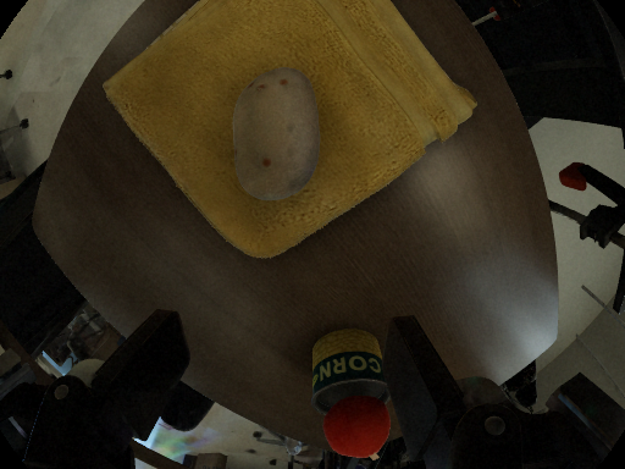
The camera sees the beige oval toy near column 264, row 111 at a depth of 3.4 inches.
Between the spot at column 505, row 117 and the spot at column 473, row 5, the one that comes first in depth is the spot at column 505, row 117.
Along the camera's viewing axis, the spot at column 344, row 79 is 4.8 inches out.
